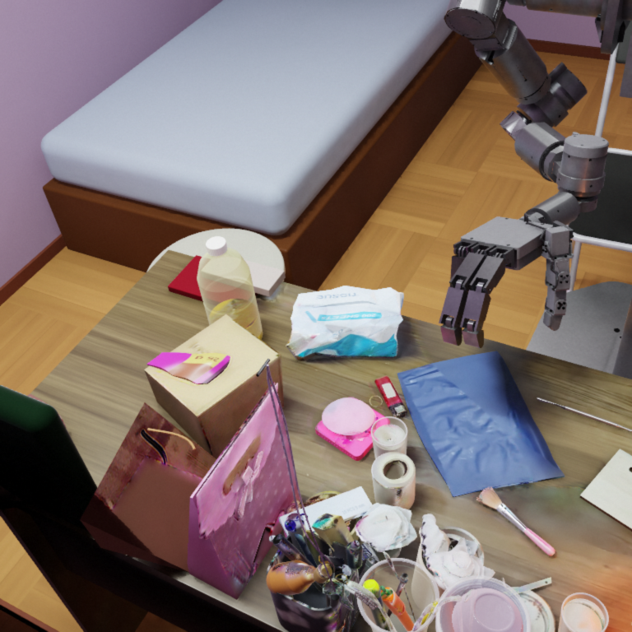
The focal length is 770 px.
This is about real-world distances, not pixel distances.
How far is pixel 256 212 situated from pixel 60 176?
778 millimetres

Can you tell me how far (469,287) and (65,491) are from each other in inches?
23.70

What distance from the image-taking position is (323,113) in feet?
8.00

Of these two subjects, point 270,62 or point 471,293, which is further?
point 270,62

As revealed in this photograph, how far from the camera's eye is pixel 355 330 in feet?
4.13

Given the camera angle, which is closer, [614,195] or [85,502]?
[85,502]

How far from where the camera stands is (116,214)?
8.298 feet

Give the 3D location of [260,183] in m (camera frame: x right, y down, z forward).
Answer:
(-0.159, -0.379, 2.199)

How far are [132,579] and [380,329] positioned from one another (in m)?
0.59

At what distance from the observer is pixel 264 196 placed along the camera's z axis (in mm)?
2184

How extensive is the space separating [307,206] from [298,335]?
3.933 ft

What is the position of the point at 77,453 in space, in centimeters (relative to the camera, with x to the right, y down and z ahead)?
(-30.8, 17.8, 99.6)

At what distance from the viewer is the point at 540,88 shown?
52.77 inches

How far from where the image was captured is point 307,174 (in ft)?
7.50

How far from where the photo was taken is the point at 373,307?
1259 millimetres

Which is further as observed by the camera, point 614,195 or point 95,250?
point 95,250

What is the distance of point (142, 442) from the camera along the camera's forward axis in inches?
40.56
